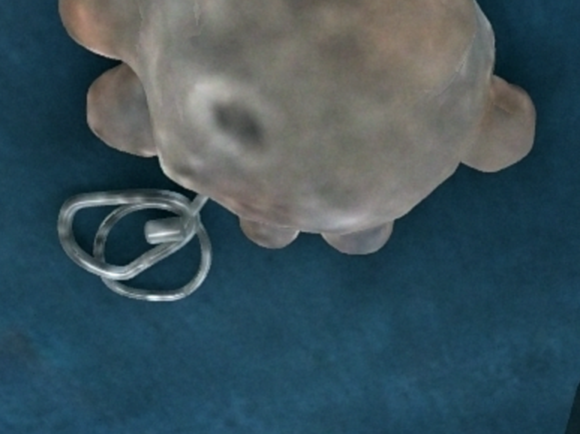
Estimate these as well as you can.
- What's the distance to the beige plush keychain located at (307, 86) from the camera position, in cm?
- Somewhere near 12.7 centimetres.
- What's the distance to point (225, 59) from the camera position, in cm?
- Somewhere near 12.7 centimetres.
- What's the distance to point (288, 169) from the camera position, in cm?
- Somewhere near 13.5 centimetres.
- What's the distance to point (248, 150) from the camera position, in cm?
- Somewhere near 13.4 centimetres.
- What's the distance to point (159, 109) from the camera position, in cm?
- Somewhere near 13.9 centimetres.
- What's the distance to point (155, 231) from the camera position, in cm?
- Somewhere near 19.1 centimetres.
